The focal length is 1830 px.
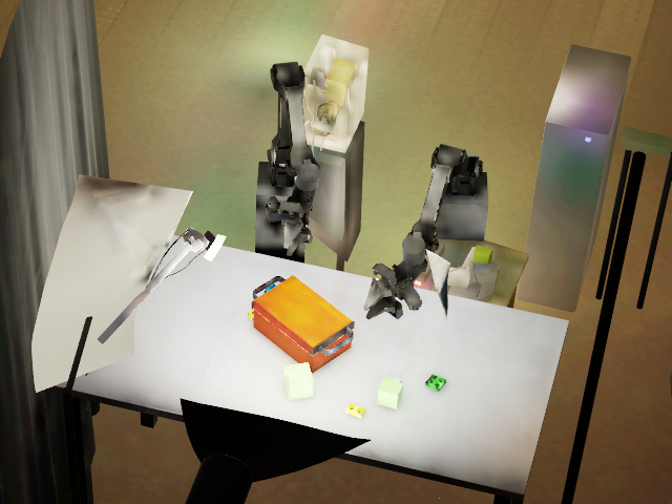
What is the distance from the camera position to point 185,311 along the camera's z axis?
4.695 metres

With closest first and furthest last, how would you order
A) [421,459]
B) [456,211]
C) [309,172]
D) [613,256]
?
[613,256], [421,459], [309,172], [456,211]

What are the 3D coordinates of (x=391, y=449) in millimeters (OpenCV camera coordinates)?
(132, 474, 4392)

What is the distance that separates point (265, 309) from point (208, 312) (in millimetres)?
192

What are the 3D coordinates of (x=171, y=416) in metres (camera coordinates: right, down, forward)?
(-0.399, 0.399, 4.453)

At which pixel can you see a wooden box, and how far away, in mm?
(314,343), 4499 mm

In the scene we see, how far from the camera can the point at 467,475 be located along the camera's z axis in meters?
4.346

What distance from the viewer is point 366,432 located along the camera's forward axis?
4429mm

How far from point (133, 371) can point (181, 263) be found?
1.313ft

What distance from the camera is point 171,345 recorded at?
15.110ft

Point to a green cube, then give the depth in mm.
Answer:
(296, 374), 4472 mm

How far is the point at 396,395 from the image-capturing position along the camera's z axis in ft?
14.603

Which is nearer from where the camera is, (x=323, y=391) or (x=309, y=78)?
(x=323, y=391)

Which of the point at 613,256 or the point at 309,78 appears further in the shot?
the point at 309,78

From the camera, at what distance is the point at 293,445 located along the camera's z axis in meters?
4.159

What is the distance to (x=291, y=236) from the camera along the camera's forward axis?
4663 mm

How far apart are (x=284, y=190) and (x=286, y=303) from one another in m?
0.546

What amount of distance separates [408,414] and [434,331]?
293 millimetres

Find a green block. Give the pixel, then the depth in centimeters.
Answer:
(389,391), 445.9 centimeters

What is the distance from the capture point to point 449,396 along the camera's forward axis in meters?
4.524

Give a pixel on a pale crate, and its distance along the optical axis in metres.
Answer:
[327, 50], 5.107 metres
